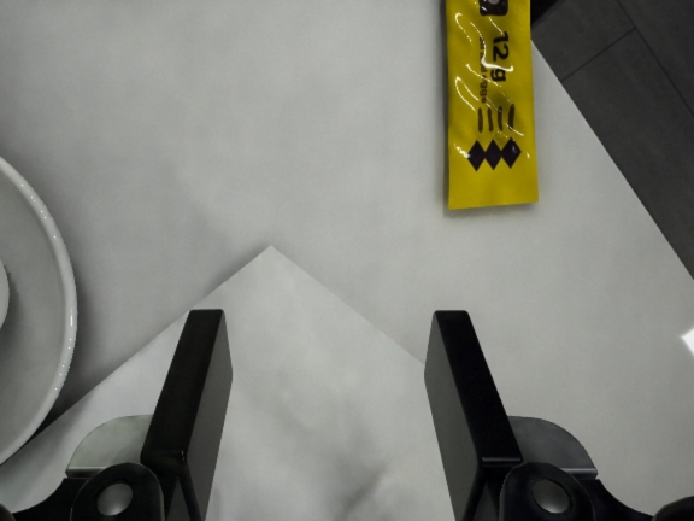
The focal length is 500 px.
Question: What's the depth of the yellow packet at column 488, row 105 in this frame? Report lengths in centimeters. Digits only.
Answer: 17.2

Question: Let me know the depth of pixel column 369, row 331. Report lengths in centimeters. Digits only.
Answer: 17.6

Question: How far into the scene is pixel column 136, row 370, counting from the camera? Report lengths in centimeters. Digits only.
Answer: 16.9

